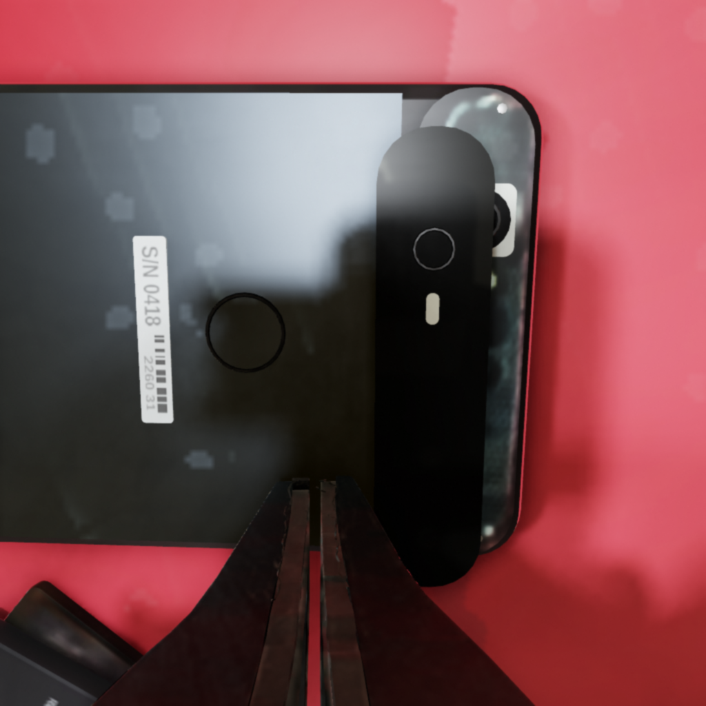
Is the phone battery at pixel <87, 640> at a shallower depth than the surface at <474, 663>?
no
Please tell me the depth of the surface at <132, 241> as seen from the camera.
9.1 cm
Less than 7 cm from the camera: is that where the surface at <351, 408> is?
no
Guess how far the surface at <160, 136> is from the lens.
8.9 cm
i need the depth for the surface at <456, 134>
8.5 cm
